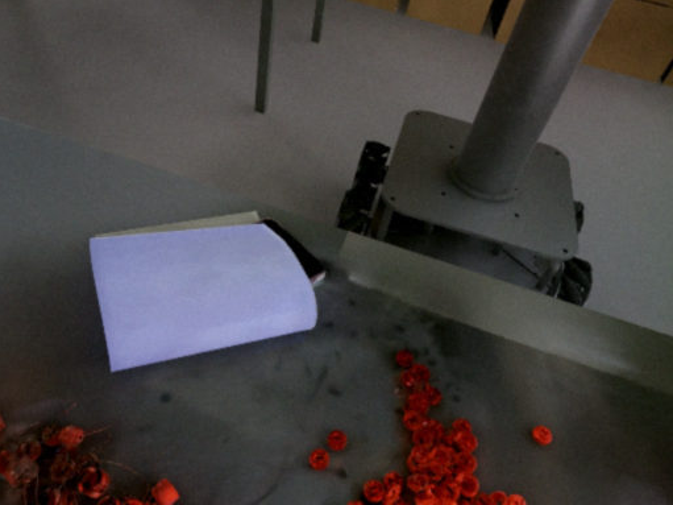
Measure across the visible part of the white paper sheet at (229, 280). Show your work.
Physical span ≈ 15.0 cm
Edge pixels: (99, 304), (301, 267)
Span in the image = √((301 - 99)² + (304 - 267)²) = 205 px
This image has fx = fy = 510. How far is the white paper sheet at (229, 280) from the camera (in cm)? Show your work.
Depth = focal length · physical span / span in the image = 510 · 15.0 / 205 = 37.3 cm
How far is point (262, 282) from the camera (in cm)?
39.0
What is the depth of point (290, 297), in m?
0.392
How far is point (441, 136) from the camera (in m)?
1.473
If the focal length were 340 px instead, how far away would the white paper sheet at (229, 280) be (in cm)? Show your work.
Depth = focal length · physical span / span in the image = 340 · 15.0 / 205 = 24.9 cm
